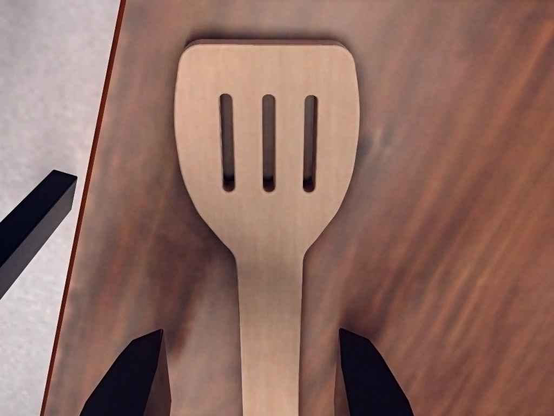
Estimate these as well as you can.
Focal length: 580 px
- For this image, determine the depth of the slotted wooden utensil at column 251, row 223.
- 5.7 inches
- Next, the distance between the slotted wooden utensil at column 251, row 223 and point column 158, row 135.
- 1.3 inches
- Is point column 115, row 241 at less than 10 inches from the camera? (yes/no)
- Yes
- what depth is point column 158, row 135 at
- 5.8 inches
